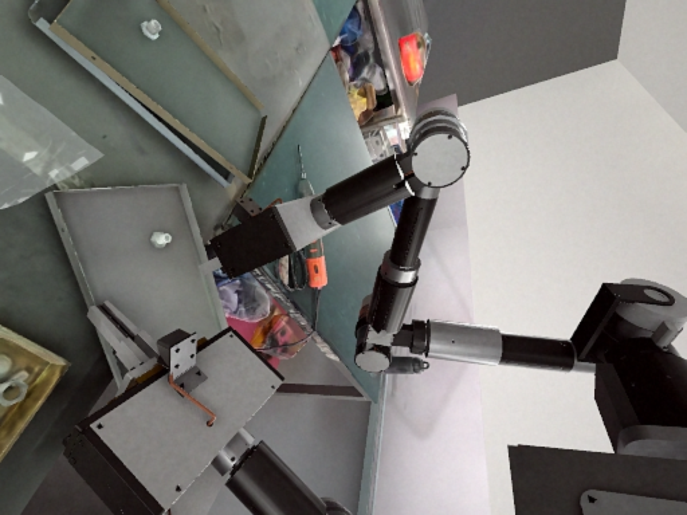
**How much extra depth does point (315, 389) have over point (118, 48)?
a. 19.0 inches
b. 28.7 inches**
b

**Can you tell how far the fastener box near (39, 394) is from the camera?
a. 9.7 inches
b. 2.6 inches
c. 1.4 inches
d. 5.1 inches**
a

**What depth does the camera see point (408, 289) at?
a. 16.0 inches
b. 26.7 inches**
a

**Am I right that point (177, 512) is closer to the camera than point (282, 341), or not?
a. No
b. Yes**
b

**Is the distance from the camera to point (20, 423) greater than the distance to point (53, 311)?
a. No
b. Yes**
a

